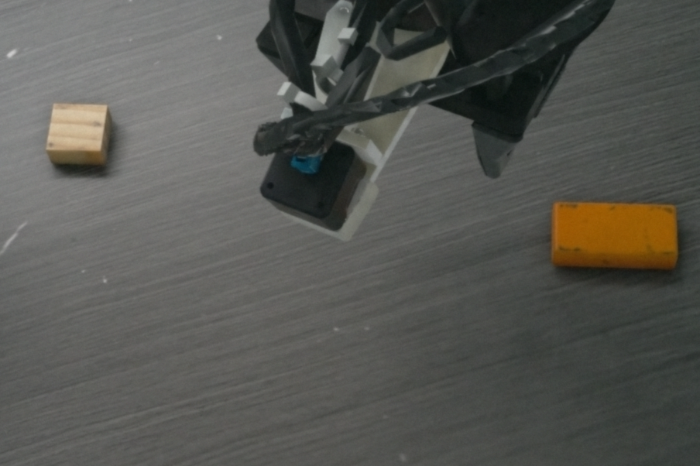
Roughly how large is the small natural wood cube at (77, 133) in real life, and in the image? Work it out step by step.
Physical span ≈ 3.2 cm
Endpoints: (48, 133), (109, 135)
Span in the image = √((109 - 48)² + (135 - 133)²) = 61 px
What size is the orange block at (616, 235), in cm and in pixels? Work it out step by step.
Physical span ≈ 5.8 cm
Endpoints: (552, 233), (676, 237)
Span in the image = √((676 - 552)² + (237 - 233)²) = 124 px
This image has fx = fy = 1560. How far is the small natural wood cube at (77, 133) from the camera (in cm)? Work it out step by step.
Distance from the camera = focal length × physical span / span in the image = 1560 × 3.2 / 61 = 81.8 cm
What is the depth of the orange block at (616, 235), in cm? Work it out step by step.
Distance from the camera = focal length × physical span / span in the image = 1560 × 5.8 / 124 = 73.0 cm
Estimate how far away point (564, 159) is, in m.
0.79
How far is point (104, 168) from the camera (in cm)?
82.2
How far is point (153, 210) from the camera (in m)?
0.81
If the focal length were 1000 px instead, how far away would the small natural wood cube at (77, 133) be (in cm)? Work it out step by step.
Distance from the camera = focal length × physical span / span in the image = 1000 × 3.2 / 61 = 52.5 cm
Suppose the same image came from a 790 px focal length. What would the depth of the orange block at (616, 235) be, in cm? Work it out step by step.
Distance from the camera = focal length × physical span / span in the image = 790 × 5.8 / 124 = 37.0 cm
